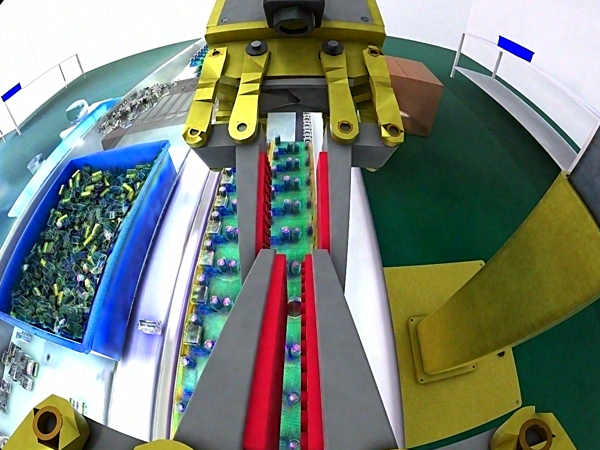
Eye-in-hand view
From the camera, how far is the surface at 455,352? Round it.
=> 0.39 m
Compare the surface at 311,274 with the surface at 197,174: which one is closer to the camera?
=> the surface at 311,274
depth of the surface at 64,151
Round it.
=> 0.41 m
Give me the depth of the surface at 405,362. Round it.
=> 0.54 m
